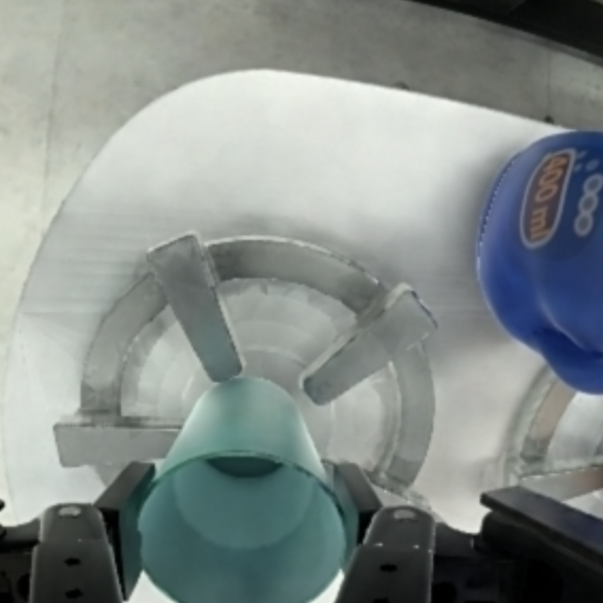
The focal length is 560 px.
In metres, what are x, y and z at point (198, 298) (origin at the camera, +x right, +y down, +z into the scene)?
(-0.032, -0.001, 0.171)

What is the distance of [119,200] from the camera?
18.8cm

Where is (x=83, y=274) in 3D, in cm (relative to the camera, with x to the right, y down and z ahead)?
(-7.9, -1.0, 19.3)

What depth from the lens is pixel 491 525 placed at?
3.54 inches

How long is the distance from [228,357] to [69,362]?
6.8 centimetres

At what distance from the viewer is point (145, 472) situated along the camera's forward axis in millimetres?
127

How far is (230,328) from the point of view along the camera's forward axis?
0.179 metres

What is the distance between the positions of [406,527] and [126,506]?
57 mm

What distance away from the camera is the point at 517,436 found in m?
0.210

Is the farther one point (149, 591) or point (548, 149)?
point (149, 591)

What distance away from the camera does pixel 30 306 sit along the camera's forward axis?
0.634 ft

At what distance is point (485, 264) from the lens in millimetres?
177

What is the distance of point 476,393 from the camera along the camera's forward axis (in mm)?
211

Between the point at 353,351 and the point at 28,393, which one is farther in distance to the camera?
the point at 28,393

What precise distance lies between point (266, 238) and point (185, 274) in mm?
32

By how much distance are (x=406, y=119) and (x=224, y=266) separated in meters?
0.083

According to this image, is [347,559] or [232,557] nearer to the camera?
[347,559]
